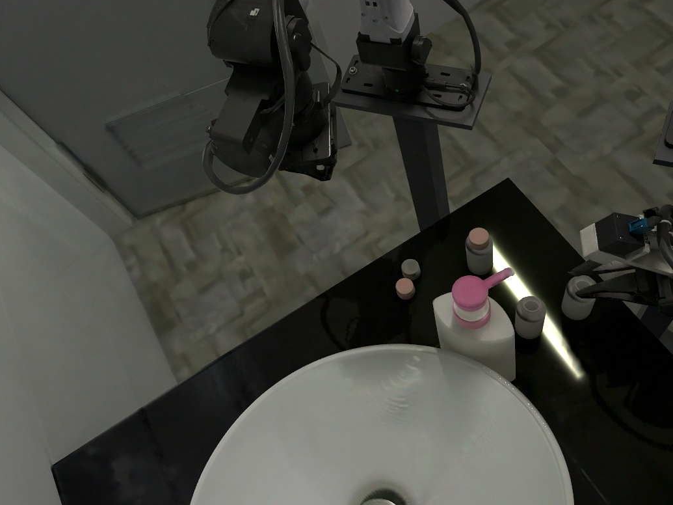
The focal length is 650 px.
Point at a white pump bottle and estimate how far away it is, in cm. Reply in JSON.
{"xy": [471, 308], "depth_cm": 59.7}
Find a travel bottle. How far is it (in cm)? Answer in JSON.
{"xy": [527, 317], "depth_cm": 75.2}
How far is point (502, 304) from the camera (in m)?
0.84
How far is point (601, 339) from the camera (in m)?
0.79
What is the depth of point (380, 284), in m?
0.90
